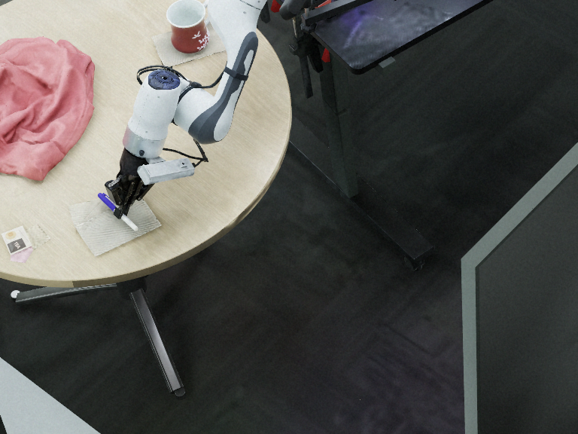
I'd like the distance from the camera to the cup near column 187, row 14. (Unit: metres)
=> 4.70 meters
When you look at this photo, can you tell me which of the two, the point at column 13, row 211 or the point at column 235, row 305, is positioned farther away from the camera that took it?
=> the point at column 235, row 305
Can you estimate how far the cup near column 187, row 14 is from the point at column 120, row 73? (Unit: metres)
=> 0.21 meters
